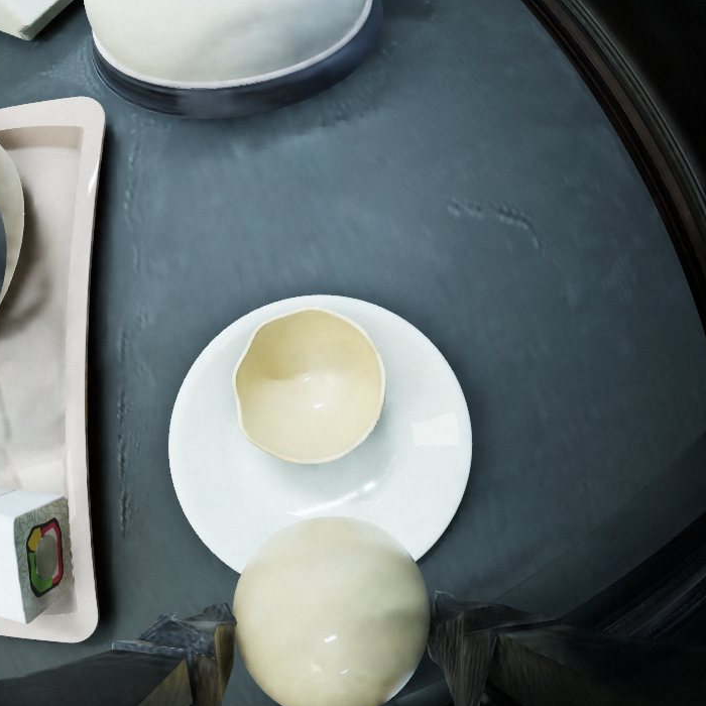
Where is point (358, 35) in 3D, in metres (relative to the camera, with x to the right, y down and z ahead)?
(0.006, -0.130, 0.158)

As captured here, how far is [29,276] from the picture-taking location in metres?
0.14

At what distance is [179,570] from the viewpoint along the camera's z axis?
0.471 feet

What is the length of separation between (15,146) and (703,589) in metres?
0.36

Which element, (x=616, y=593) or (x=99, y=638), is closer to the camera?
(x=99, y=638)

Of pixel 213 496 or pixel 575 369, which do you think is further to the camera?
pixel 575 369

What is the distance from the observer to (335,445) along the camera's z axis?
135 millimetres

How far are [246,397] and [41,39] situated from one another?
8.34 inches

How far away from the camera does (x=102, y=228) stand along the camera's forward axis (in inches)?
5.95

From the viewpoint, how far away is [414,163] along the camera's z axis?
16.7cm

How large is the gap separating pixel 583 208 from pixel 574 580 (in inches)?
6.10

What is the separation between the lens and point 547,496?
162 millimetres

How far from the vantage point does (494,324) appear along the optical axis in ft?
0.54

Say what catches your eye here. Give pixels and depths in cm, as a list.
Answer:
- cream-yellow egg [309, 595]: 6.8 cm
- white kettle [219, 22]: 12.0 cm

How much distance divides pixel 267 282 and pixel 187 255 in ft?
0.10

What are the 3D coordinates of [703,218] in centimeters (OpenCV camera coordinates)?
(16.6, -6.6, 16.8)

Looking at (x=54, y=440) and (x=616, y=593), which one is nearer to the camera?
(x=54, y=440)

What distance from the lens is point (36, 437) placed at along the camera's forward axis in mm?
139
